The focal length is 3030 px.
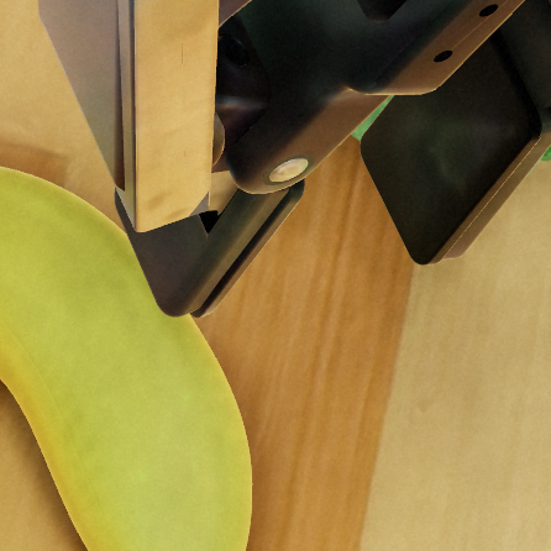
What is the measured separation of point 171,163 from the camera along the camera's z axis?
35.2cm

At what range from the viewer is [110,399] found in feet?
1.476

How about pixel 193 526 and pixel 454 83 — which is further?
pixel 193 526

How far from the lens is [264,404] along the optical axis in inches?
19.19

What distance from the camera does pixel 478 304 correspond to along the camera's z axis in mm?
499

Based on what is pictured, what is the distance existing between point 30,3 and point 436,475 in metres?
0.109

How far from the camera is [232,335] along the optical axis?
49.3 cm

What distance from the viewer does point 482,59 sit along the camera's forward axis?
41.3 cm

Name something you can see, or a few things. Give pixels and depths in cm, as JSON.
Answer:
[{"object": "yellow banana", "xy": [183, 496], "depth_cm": 44.9}]

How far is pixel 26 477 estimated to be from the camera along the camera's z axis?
1.567 ft

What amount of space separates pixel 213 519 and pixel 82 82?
112 mm

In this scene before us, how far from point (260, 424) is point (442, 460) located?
30 mm

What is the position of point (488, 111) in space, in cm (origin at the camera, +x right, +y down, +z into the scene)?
(2.9, -2.2, 41.4)

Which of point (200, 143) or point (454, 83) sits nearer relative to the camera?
point (200, 143)

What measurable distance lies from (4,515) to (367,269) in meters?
0.074

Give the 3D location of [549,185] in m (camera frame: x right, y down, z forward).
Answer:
(0.046, -0.015, 0.511)

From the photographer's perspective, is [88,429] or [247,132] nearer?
[247,132]

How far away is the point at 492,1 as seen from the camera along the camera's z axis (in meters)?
0.348
